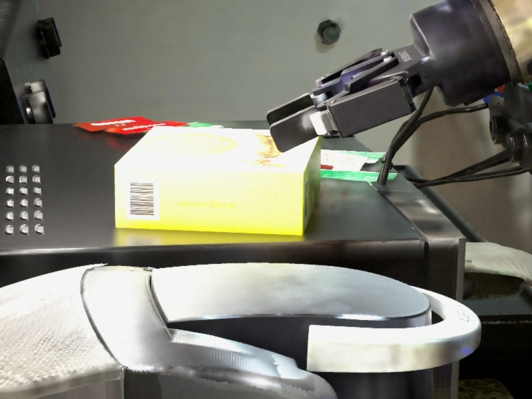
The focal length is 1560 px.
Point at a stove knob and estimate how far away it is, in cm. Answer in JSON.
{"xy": [45, 41], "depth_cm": 214.6}
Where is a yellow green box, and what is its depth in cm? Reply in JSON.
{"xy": [200, 158], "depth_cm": 112.3}
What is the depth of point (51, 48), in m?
2.149
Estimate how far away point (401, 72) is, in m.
1.098
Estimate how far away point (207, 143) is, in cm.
118.1
